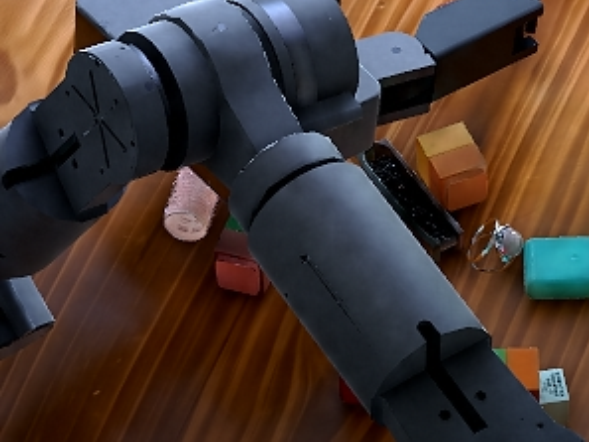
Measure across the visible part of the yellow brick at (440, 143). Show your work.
True size ≈ 4.1 cm
Opposite edges: (416, 167), (462, 122)
Size in the image = √((462 - 416)² + (167 - 122)²) = 64 px
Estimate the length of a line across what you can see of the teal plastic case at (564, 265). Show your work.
True size ≈ 4.0 cm
Opposite edges: (564, 238), (566, 299)
Size in the image = √((566 - 564)² + (299 - 238)²) = 61 px
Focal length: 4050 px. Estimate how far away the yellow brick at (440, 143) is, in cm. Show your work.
Distance from the camera = focal length · true size / size in the image = 4050 · 4.1 / 64 = 259.5 cm
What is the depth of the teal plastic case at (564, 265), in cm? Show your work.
Distance from the camera = focal length · true size / size in the image = 4050 · 4.0 / 61 = 265.6 cm
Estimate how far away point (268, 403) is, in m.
2.444
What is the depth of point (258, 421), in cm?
243.4
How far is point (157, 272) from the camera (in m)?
2.511
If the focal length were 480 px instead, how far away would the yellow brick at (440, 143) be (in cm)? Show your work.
Distance from the camera = focal length · true size / size in the image = 480 · 4.1 / 64 = 30.7 cm
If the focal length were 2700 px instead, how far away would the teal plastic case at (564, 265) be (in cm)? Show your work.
Distance from the camera = focal length · true size / size in the image = 2700 · 4.0 / 61 = 177.0 cm
